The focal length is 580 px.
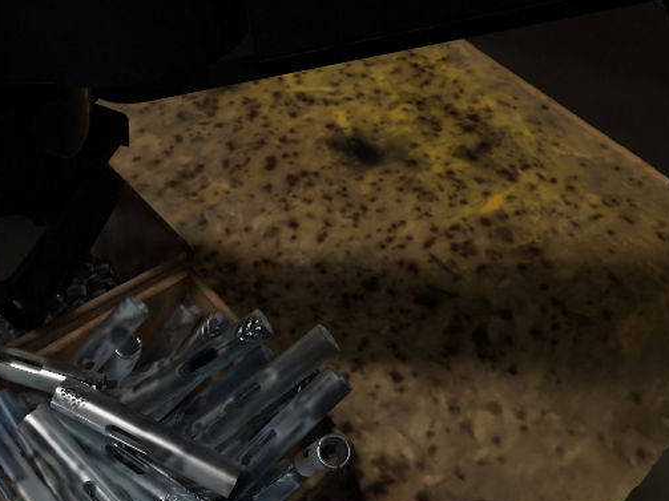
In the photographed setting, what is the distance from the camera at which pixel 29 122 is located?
0.572 ft

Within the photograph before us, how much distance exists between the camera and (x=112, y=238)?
322 mm

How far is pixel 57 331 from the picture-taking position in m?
0.223

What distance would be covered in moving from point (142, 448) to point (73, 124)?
0.114 metres

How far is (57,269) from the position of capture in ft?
0.713

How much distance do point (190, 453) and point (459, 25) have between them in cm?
14.7

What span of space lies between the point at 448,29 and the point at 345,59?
2.5 centimetres

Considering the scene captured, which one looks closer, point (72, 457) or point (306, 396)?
point (72, 457)

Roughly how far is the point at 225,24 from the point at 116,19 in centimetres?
2.7

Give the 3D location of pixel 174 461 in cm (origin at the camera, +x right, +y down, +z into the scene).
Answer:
(-5.5, 7.2, 18.2)

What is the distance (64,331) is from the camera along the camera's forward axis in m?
0.226

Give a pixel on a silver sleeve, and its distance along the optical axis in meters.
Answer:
[112,412], 0.182 meters

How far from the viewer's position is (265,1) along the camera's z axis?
0.440 ft

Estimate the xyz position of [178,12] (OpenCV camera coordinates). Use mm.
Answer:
(-37, -53, 136)

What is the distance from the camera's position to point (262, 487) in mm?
217

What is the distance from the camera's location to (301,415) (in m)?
0.202
